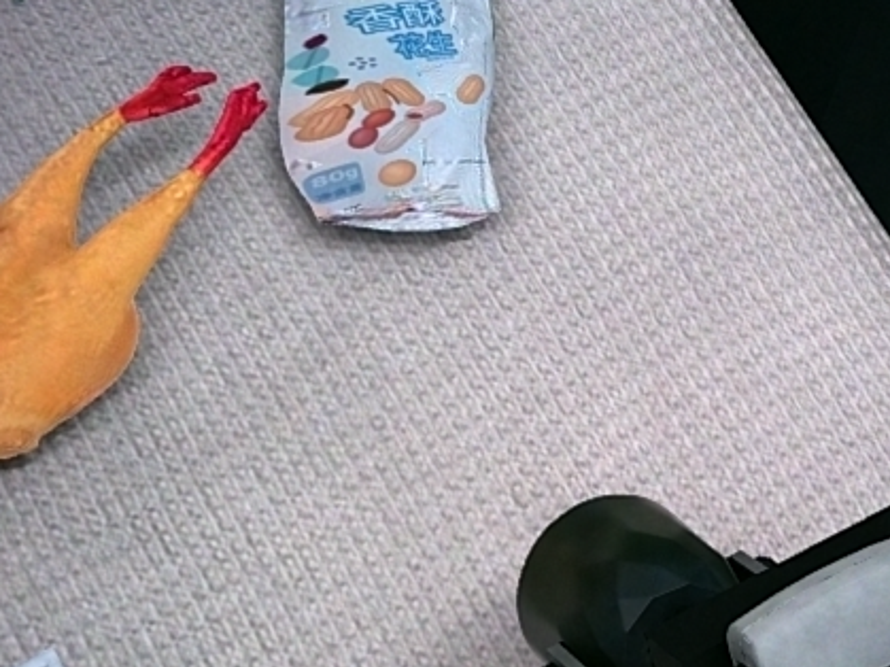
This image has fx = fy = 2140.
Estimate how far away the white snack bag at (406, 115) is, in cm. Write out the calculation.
Physical size ≈ 9.4 cm
Edges: (278, 115), (488, 115)
Apparent size = 488 - 278 = 210 px
Depth = focal length * physical size / apparent size = 2140 * 9.4 / 210 = 95.8 cm
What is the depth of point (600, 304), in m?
0.976
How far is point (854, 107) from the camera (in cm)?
130.4
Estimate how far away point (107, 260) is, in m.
0.876
